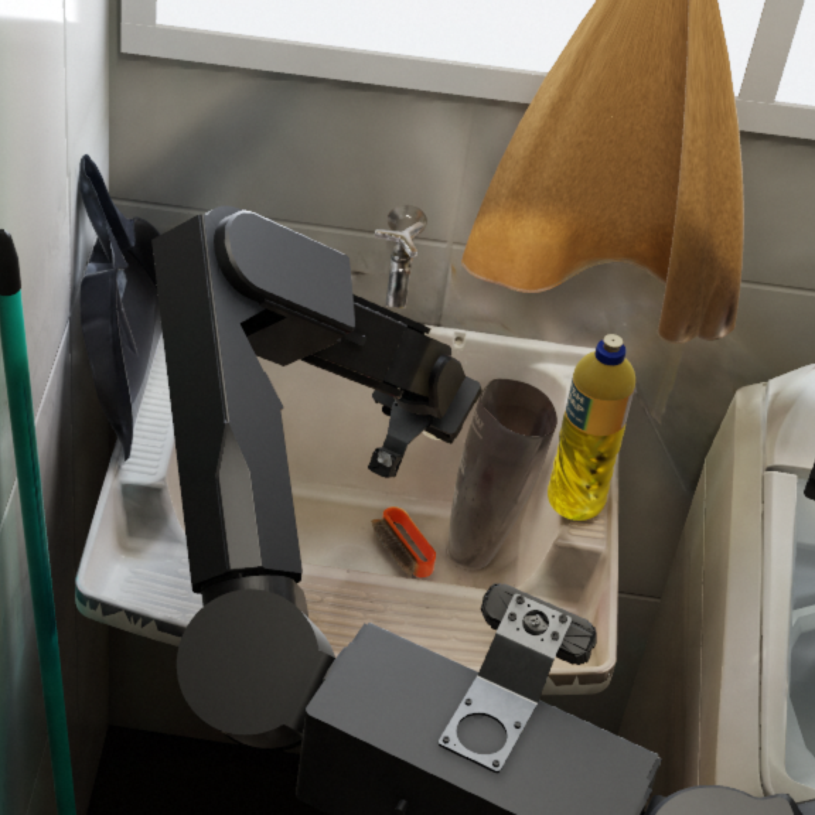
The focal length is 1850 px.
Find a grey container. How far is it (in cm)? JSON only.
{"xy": [491, 463], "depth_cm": 214.3}
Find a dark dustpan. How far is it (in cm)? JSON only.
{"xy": [130, 313], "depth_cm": 207.1}
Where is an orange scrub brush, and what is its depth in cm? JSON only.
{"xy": [392, 535], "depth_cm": 225.6}
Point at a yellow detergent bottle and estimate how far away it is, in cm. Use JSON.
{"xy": [594, 416], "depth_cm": 186.0}
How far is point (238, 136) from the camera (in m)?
2.018
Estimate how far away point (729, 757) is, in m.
1.742
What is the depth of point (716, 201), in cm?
183.6
